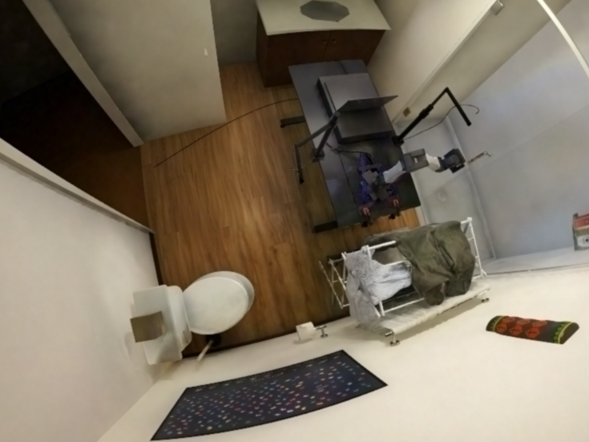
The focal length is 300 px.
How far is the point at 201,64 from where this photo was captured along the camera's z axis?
5.732ft

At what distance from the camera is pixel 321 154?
1.790 meters

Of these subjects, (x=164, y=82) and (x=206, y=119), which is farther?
(x=206, y=119)

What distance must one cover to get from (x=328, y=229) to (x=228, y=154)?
1.077 m

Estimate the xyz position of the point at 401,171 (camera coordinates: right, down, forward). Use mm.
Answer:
(551, -258, 1471)

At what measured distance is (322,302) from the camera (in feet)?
7.845

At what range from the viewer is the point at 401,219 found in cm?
262.2

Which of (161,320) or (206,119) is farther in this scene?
(206,119)

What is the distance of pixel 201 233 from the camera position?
7.802 feet

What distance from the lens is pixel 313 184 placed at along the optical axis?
2.580 m

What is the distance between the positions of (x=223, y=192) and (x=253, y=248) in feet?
1.768

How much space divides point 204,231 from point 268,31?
1.637 metres

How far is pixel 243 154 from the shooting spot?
2.554 meters

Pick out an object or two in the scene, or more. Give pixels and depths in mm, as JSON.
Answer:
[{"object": "white rack", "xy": [342, 299], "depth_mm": 2001}, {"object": "brown box", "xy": [148, 331], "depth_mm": 1283}, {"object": "flat grey box", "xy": [355, 121], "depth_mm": 1800}, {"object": "olive green cloth", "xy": [438, 252], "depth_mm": 1438}]

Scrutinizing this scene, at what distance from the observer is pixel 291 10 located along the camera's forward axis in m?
1.953

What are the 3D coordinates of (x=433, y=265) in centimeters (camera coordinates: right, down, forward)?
(70.7, 22.7, 140.7)

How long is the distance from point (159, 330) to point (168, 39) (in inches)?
64.20

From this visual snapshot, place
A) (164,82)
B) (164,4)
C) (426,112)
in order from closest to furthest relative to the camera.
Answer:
(164,4) < (426,112) < (164,82)
